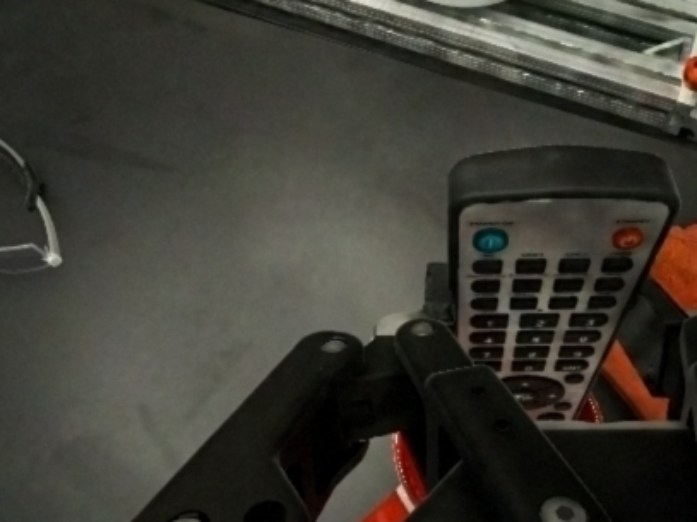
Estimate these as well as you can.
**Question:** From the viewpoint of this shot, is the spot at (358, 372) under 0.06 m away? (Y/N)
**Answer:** N

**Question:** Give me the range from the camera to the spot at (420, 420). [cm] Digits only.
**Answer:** 12.3

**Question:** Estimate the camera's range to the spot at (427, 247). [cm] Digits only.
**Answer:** 39.2

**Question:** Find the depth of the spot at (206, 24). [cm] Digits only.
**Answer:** 50.1

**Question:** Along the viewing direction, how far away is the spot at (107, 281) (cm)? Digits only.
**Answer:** 41.8

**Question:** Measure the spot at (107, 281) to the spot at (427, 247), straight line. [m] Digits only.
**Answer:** 0.219

